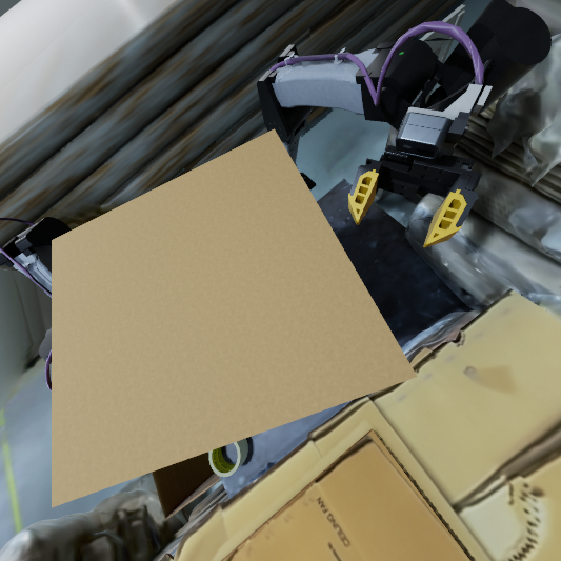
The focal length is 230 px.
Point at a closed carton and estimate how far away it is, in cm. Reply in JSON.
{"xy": [198, 341], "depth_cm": 22.9}
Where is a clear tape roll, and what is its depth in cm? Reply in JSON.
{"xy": [228, 468], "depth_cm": 61.8}
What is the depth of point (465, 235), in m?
0.564
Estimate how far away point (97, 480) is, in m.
0.210
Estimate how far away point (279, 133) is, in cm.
47.7
